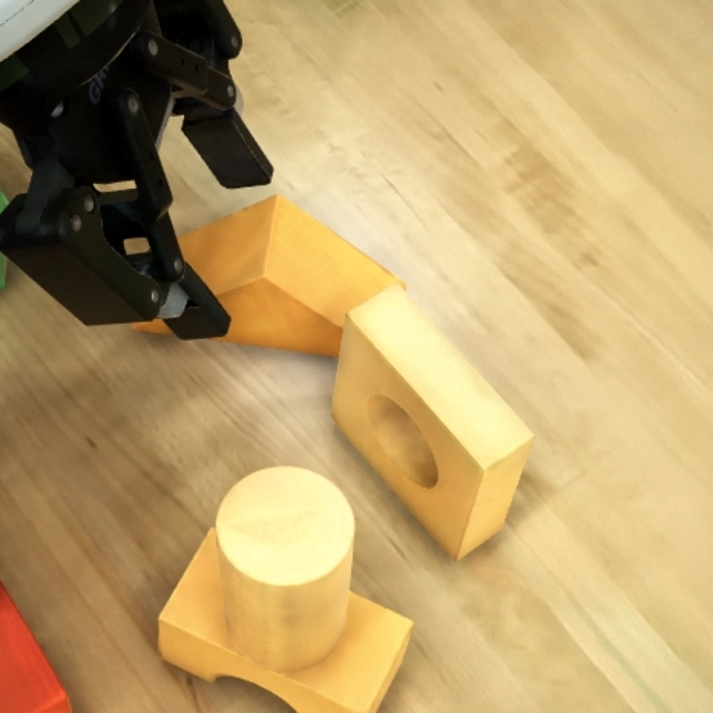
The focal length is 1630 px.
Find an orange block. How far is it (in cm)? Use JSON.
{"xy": [382, 396], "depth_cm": 58.2}
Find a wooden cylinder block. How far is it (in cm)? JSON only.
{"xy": [281, 558], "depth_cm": 46.3}
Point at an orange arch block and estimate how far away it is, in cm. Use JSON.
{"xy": [200, 611], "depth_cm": 53.3}
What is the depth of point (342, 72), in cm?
70.4
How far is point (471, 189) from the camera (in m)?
0.68
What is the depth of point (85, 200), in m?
0.50
